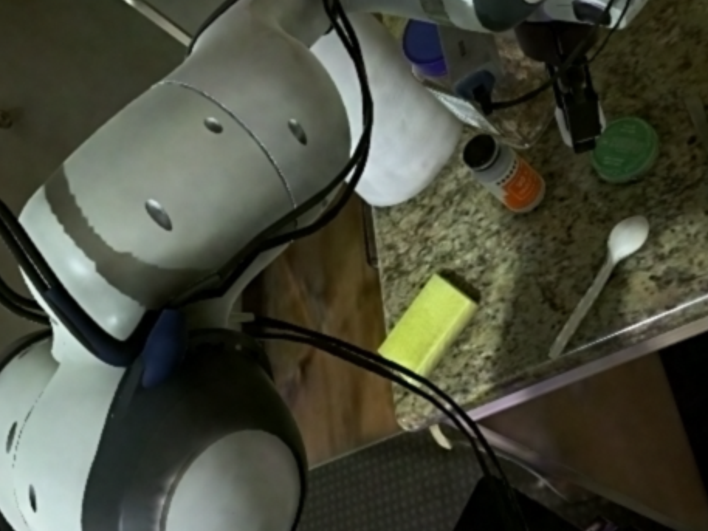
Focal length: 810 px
distance from the pill bottle at column 515, row 171 to the yellow sponge at column 420, row 342 is roughly 9 inches
A string stretched from the surface at column 45, row 240 to the surface at column 290, row 42 would measure 6 inches.
The nearer to the camera, of the yellow sponge at column 420, row 342 and the surface at column 290, row 42, is the surface at column 290, row 42.
